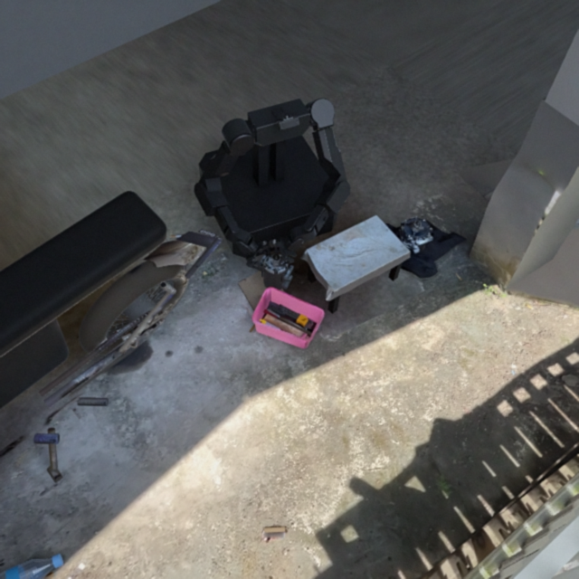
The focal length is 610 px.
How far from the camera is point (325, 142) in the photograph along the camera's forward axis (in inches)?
111.22

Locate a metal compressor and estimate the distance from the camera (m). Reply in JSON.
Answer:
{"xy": [421, 230], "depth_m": 3.149}

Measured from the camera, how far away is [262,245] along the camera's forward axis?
9.622ft

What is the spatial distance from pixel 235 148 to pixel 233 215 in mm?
438

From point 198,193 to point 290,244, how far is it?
1.740 ft

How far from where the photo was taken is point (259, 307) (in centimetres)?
292.3

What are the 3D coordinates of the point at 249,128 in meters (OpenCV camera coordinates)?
(-0.178, -0.716, 2.719)

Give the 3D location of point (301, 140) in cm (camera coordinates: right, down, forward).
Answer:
(6.7, -82.2, 338.8)

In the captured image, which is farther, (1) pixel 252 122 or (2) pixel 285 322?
(2) pixel 285 322

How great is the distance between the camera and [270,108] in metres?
2.76

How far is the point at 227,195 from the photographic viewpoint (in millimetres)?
3143

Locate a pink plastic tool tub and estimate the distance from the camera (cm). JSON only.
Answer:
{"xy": [275, 296], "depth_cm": 301.4}

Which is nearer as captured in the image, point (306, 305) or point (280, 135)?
point (280, 135)

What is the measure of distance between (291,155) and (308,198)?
0.32 meters

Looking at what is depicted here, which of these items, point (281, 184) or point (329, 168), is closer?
point (329, 168)

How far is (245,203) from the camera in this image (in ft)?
10.23

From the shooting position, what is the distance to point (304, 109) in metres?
2.76

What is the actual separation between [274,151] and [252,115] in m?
0.35

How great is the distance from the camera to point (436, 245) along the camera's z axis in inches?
129.56
